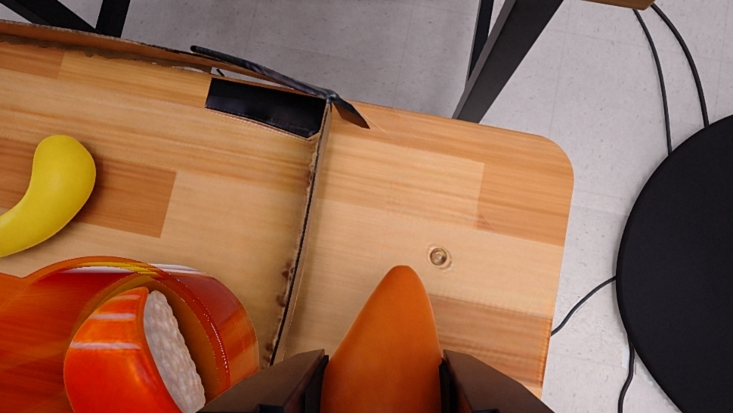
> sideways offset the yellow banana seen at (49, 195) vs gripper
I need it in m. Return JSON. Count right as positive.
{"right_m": -0.128}
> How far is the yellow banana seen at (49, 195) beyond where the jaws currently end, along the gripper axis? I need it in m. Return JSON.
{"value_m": 0.033}
